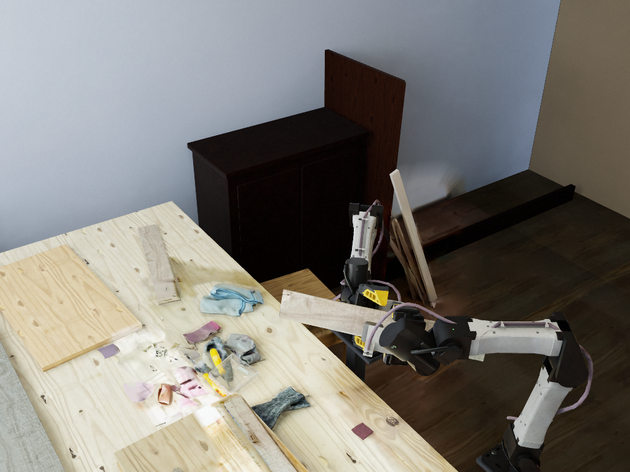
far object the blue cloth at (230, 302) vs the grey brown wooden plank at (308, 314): the blue cloth
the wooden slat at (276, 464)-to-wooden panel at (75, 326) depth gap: 50 centimetres
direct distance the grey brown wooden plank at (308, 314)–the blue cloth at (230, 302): 59 centimetres
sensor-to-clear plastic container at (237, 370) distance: 195 centimetres
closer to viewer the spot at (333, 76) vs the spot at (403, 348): the spot at (403, 348)
